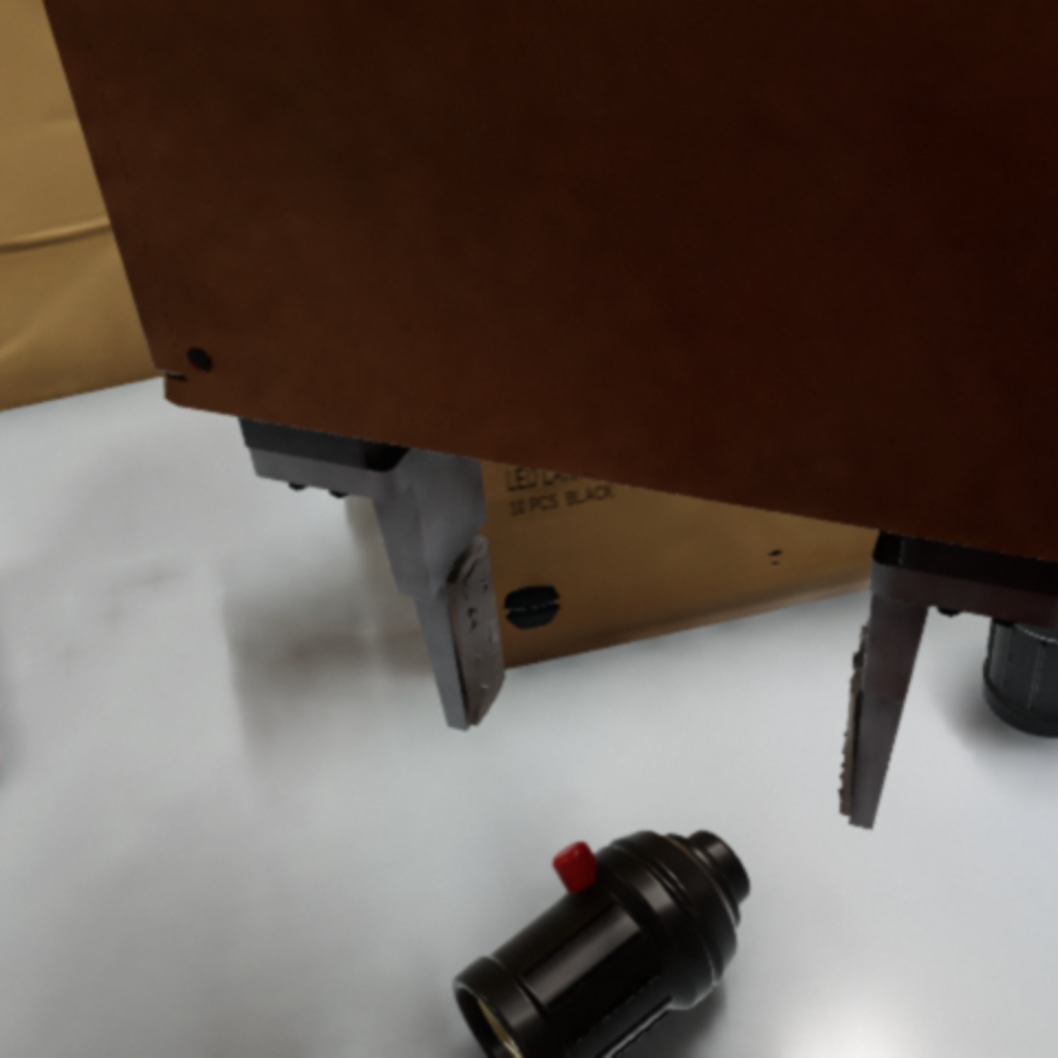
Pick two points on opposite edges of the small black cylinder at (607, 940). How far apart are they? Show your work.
Real size ~ 7.1 cm
Opposite edges: (471, 1031), (735, 855)
Size in pixels = sqrt((735 - 471)**2 + (1031 - 855)**2) = 317 px
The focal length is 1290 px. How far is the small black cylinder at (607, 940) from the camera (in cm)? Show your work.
Distance from the camera = focal length * real size / size in pixels = 1290 * 7.1 / 317 = 28.9 cm
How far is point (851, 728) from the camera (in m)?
0.225
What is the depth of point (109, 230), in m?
0.507
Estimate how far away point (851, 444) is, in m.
0.172
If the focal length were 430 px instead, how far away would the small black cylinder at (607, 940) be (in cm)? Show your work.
Distance from the camera = focal length * real size / size in pixels = 430 * 7.1 / 317 = 9.6 cm
